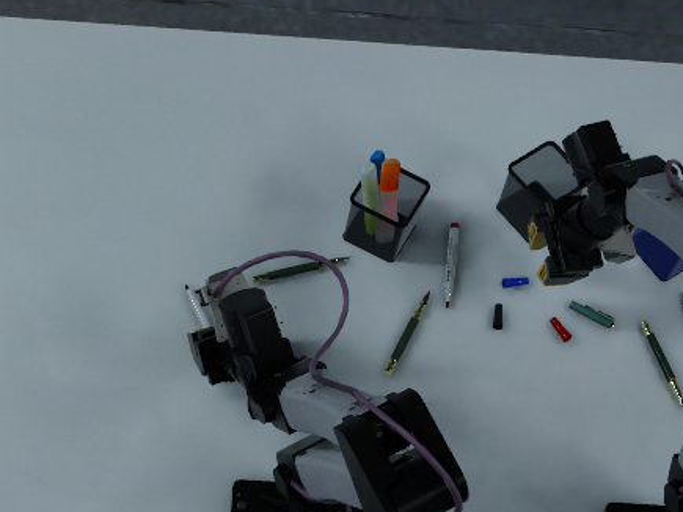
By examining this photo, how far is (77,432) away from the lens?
1.923 m

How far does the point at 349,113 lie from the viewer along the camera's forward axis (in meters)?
2.223

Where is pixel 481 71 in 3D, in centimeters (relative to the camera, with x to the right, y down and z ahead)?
(20.4, -27.0, 229.0)

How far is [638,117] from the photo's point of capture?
2280mm

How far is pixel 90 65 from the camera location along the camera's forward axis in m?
2.215

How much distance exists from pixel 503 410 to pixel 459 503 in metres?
0.484

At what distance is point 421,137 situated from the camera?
2216 millimetres

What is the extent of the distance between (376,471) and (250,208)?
679 millimetres

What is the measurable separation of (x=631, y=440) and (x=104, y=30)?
939mm

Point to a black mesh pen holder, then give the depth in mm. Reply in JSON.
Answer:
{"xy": [379, 228], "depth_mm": 2050}

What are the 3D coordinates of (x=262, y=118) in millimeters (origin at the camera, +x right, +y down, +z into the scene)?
(-110, -193, 2202)

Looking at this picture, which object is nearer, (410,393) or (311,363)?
(410,393)

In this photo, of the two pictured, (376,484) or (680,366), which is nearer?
(376,484)

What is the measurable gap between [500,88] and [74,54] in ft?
2.015

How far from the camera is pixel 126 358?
78.08 inches

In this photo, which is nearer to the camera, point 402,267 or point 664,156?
point 402,267

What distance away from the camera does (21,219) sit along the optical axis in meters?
2.072

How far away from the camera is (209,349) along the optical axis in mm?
1877
